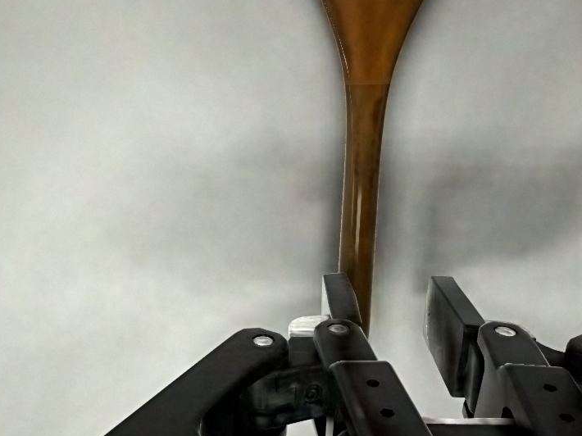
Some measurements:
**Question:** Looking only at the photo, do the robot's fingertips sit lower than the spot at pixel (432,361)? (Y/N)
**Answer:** N

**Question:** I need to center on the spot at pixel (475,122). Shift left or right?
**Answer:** right

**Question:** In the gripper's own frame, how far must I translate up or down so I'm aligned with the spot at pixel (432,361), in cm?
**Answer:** 3.4 down

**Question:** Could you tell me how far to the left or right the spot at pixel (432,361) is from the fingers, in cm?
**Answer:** 2.5 right

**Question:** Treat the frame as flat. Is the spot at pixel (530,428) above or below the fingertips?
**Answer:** below

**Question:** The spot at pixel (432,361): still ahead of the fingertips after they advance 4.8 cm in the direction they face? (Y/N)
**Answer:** N

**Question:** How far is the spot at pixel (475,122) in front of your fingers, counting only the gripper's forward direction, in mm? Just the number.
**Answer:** 18

